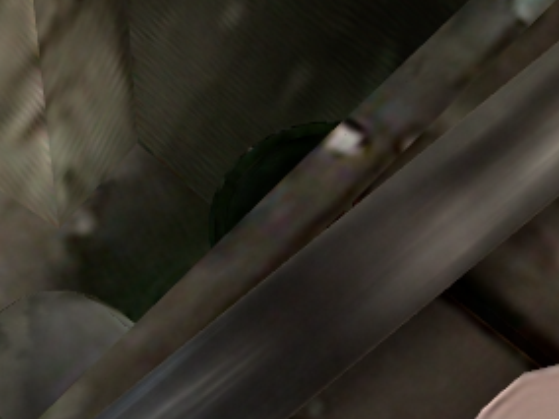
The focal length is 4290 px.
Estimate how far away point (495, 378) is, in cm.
97.8
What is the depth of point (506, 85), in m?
0.982
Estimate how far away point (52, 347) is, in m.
1.580
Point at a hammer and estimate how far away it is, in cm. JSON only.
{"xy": [386, 239], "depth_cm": 96.0}
